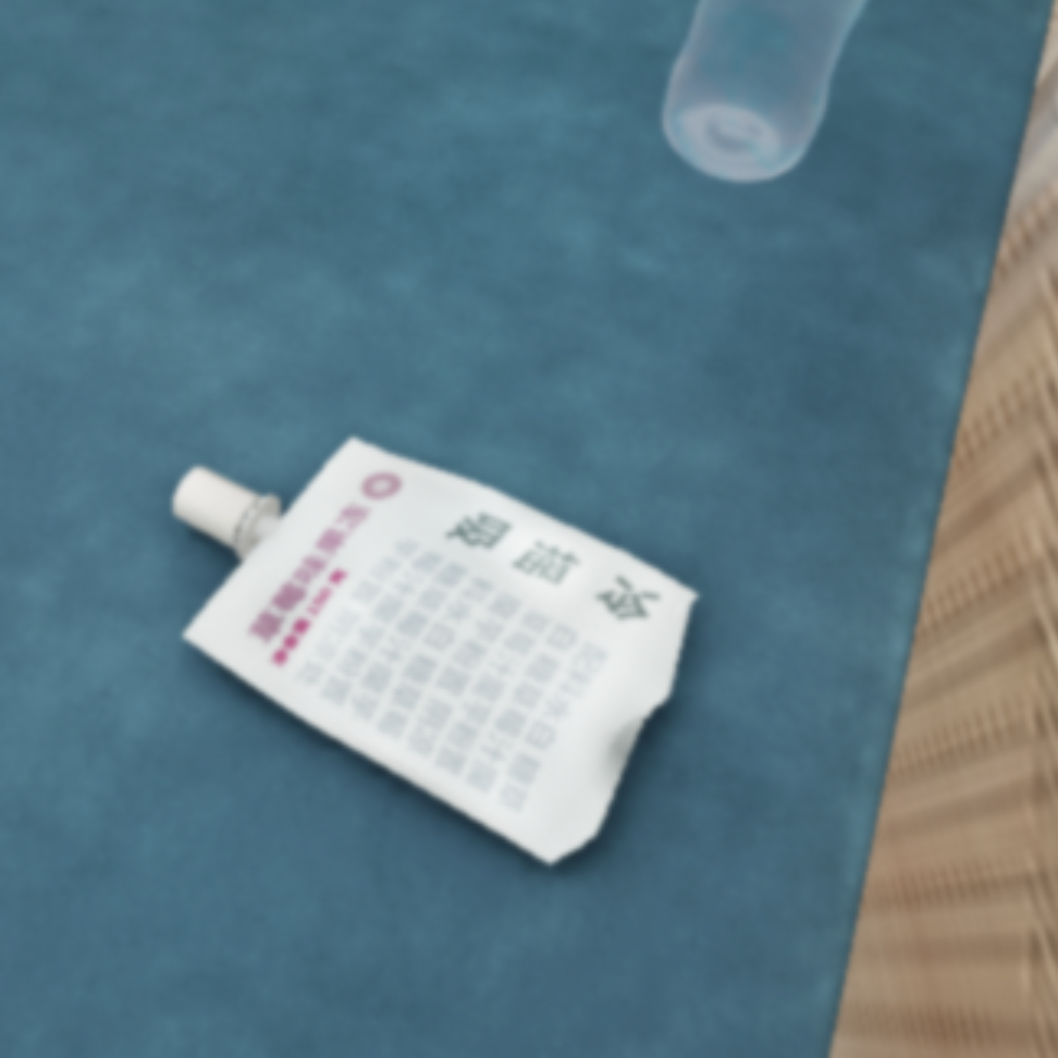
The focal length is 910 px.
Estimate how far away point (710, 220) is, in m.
0.326
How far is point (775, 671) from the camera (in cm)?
25.3
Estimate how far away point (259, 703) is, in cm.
24.2
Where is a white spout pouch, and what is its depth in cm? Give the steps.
Position in the image: (393, 657)
Edge pixels: (242, 516), (636, 735)
Size in pixels = sqrt((636 - 242)**2 + (735 - 516)**2) = 451 px
Actual size ~ 11.8 cm
Distance = focal length * actual size / size in pixels = 910 * 11.8 / 451 = 23.8 cm
